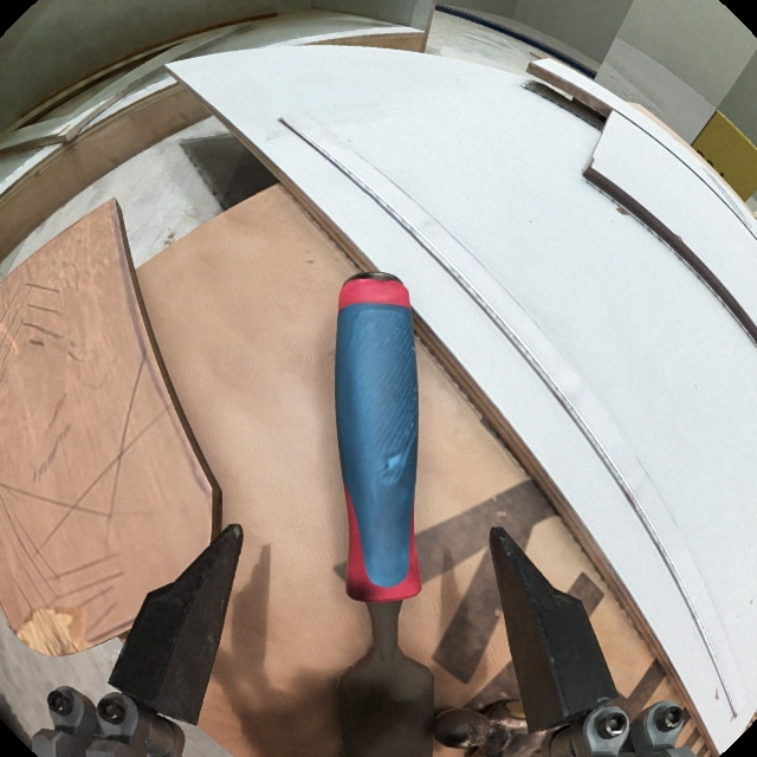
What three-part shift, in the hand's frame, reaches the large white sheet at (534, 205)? 116 millimeters to the right / 106 millimeters up / 176 millimeters forward
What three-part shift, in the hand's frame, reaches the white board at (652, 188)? 279 millimeters to the right / 156 millimeters up / 225 millimeters forward
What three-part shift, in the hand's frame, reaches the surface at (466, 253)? 53 millimeters to the right / 68 millimeters up / 124 millimeters forward
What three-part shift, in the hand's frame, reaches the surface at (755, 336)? 403 millimeters to the right / 33 millimeters up / 143 millimeters forward
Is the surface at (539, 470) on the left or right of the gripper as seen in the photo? Right
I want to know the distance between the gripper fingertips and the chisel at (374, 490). 25 millimeters
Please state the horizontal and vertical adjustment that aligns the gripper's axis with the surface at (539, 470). 79 millimeters to the right / 19 millimeters down
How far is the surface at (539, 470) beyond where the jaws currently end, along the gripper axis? 46 millimeters
